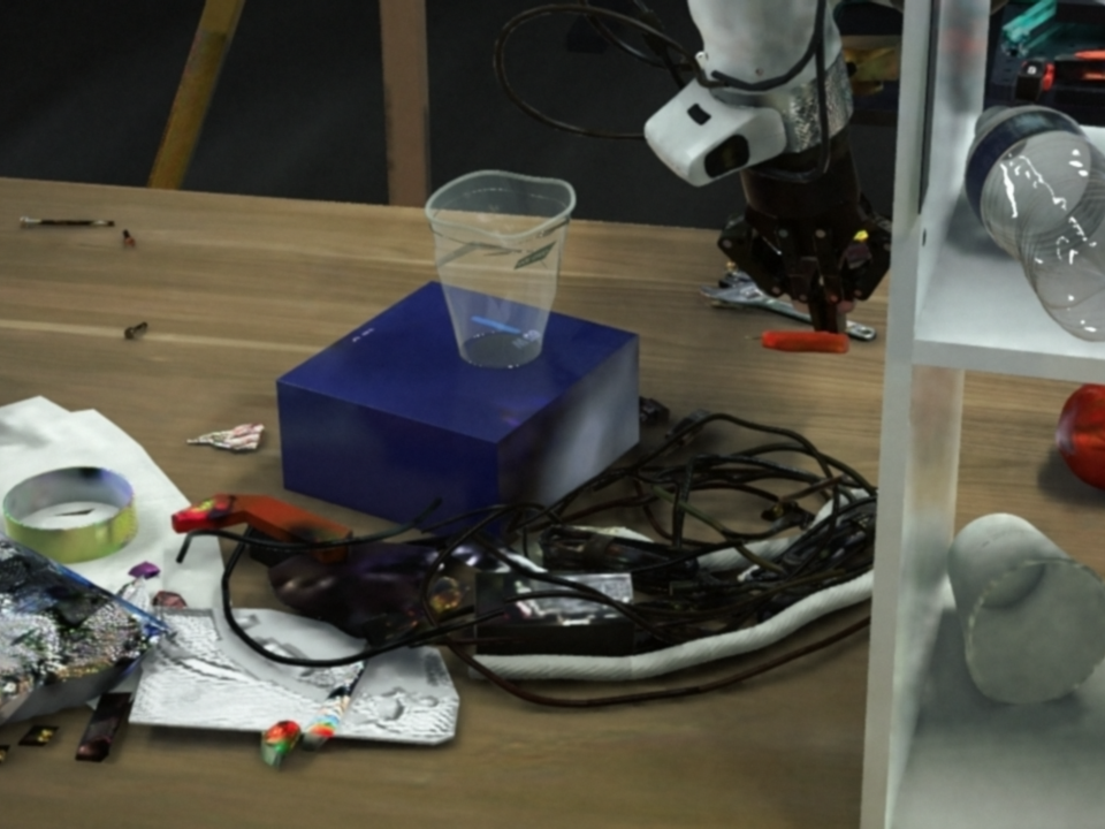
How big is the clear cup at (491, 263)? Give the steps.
Physical size ~ 13.0 cm
Opposite edges: (476, 364), (505, 171)
Apparent size = sqrt((505 - 476)**2 + (364 - 171)**2) = 195 px
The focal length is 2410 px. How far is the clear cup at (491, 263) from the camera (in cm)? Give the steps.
Depth = focal length * physical size / apparent size = 2410 * 13.0 / 195 = 160.7 cm
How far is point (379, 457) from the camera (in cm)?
154.9
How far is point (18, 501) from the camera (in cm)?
154.9
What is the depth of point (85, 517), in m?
1.56
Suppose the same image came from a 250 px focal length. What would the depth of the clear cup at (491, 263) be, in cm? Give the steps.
Depth = focal length * physical size / apparent size = 250 * 13.0 / 195 = 16.7 cm
